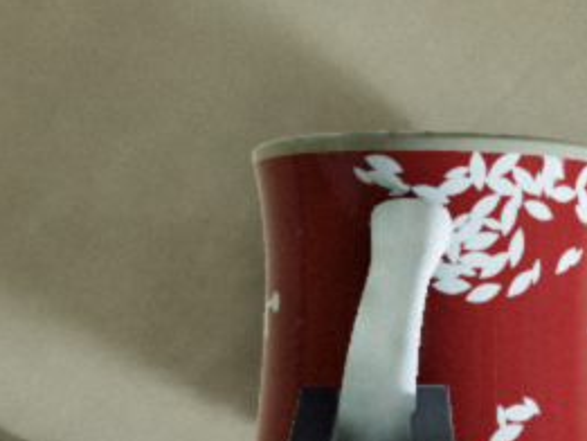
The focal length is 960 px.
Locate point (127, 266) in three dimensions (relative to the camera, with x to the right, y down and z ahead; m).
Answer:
(-0.051, 0.014, 0.304)

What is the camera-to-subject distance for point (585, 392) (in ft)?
0.713

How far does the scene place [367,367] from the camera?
0.168 metres

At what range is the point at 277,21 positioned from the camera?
304 millimetres

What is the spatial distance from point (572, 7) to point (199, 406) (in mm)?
170

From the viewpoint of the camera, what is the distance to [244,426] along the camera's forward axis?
0.974 feet

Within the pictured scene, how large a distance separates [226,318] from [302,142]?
99 mm

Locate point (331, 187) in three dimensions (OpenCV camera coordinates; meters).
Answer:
(0.009, -0.007, 0.212)

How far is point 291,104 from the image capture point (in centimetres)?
30.1

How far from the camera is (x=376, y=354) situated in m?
0.170

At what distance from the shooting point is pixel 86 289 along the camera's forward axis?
30.5 cm

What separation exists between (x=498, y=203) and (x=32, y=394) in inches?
6.63

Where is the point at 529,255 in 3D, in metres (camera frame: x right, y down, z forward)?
(0.052, 0.008, 0.207)

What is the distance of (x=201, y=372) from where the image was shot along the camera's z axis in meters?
0.299

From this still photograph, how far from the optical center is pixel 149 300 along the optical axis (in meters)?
0.303
